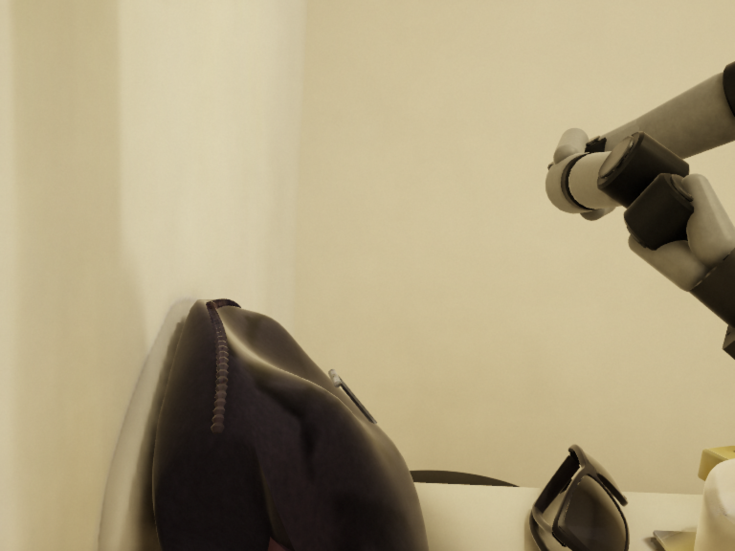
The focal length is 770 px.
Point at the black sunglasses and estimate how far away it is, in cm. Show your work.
Pixel: (586, 499)
Edges: (537, 497), (626, 497)
Size in pixels = 626 - 537 = 89 px
Real size: about 5.5 cm
Distance = focal length * real size / size in pixels = 770 * 5.5 / 89 = 47.6 cm
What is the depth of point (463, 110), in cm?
208.7
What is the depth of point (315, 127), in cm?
207.2
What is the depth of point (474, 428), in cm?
220.1
